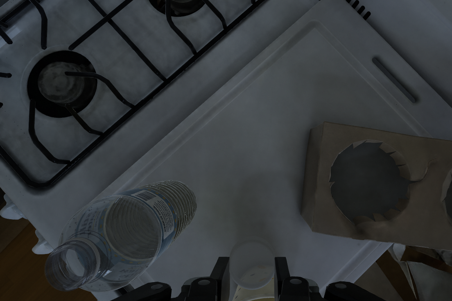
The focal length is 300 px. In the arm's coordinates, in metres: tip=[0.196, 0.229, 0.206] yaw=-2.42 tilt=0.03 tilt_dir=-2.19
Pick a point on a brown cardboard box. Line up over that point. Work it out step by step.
Brown cardboard box: pixel (438, 189)
Going straight down, the gripper lands at: (253, 214)
Gap right in the picture ≈ 0.183 m
Gap up in the picture ≈ 0.037 m
Picture right, in the arm's axes = (cos(yaw), sin(yaw)) = (cos(-2.42), sin(-2.42)) = (-0.751, -0.661)
Picture up, in the arm's axes = (-sin(yaw), cos(yaw)) = (0.661, -0.751)
Move = gap right × picture right + gap up × picture up = 0.183 × (-0.751, -0.661) + 0.037 × (0.661, -0.751) = (-0.113, -0.149) m
New position = tip + move = (0.196, 0.229) + (-0.113, -0.149) = (0.083, 0.080) m
Length of the move = √((-0.113)² + (-0.149)²) = 0.187 m
Lined up to begin with (within 0.02 m)? 0.187 ≥ 0.02, so no
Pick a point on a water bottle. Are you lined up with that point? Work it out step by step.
Water bottle: pixel (108, 250)
Going straight down, the gripper lands at: (253, 214)
Gap right in the picture ≈ -0.088 m
Gap up in the picture ≈ 0.011 m (as if seen from straight overhead; perspective puts the point's pixel below the landing spot)
Picture right, in the arm's axes = (cos(yaw), sin(yaw)) = (cos(-2.42), sin(-2.42)) = (-0.751, -0.661)
Picture up, in the arm's axes = (-sin(yaw), cos(yaw)) = (0.661, -0.751)
Move = gap right × picture right + gap up × picture up = -0.088 × (-0.751, -0.661) + 0.011 × (0.661, -0.751) = (0.073, 0.050) m
New position = tip + move = (0.196, 0.229) + (0.073, 0.050) = (0.269, 0.279) m
Length of the move = √(0.073² + 0.050²) = 0.088 m
Lined up (within 0.02 m)? 0.088 ≥ 0.02, so no
